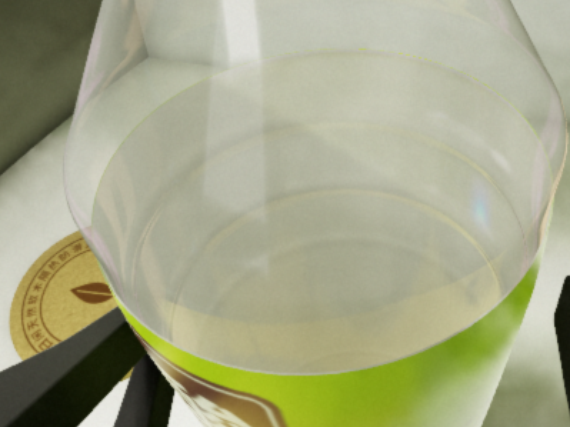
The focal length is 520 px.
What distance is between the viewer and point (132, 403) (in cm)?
10.0

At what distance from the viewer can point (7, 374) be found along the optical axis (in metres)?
0.07

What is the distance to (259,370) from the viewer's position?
0.05m

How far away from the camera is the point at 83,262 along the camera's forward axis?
25.7 cm

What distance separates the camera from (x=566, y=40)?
0.26 meters

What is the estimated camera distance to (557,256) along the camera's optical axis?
0.734 feet

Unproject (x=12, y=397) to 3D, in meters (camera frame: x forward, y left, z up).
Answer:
(0.063, 0.039, -0.027)

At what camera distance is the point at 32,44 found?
1.077 ft

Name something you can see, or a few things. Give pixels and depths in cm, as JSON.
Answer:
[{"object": "bottle", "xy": [252, 223], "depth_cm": 3.8}]

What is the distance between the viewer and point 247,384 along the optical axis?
4.9cm

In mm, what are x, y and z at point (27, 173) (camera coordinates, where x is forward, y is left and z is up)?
(333, 182, 23)
